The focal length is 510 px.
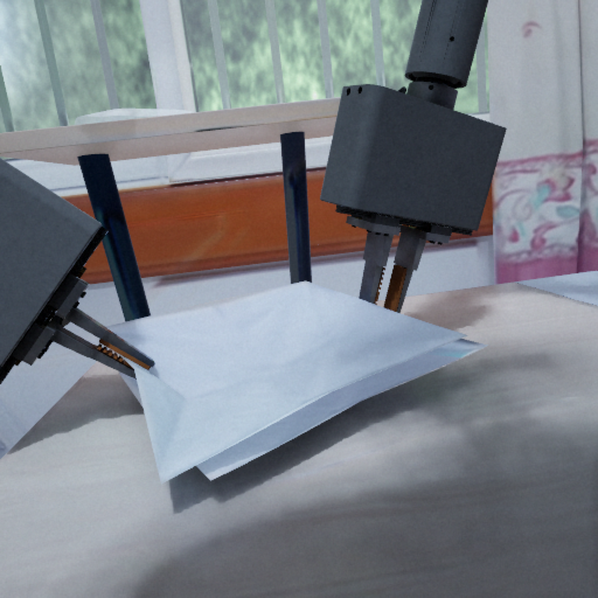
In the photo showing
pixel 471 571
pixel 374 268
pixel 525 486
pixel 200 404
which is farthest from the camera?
pixel 374 268

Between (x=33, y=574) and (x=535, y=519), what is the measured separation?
0.711ft

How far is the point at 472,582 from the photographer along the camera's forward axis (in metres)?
0.187

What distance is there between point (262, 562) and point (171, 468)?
0.218 feet

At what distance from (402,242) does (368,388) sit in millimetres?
139

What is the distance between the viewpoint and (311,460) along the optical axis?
283 millimetres

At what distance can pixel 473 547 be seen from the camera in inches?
8.03

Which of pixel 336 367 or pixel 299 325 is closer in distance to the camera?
pixel 336 367

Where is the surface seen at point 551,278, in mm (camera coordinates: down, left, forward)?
(-25, -313, 629)

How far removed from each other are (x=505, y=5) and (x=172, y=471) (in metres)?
0.824

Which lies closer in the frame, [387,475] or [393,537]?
[393,537]

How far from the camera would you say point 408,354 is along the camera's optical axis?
33.2 centimetres

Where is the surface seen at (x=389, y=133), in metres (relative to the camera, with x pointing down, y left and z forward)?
(-0.114, -0.063, 0.352)

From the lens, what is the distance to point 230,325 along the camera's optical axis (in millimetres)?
427

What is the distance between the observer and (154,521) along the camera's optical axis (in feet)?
0.807

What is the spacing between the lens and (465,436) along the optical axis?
0.289 metres

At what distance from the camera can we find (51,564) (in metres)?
0.224
